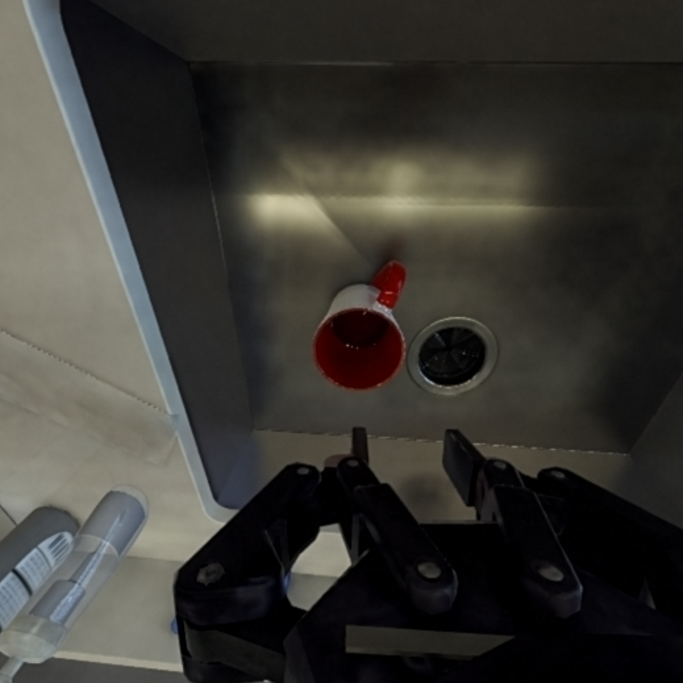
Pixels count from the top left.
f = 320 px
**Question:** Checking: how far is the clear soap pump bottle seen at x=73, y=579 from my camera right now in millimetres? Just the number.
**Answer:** 248

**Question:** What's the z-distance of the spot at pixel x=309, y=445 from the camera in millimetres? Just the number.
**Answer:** 456

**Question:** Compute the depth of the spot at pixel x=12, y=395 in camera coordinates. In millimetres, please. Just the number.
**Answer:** 285

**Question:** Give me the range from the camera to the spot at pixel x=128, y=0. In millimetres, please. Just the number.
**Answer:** 226

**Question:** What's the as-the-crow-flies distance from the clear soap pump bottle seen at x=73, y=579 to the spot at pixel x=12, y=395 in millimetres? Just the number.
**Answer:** 169

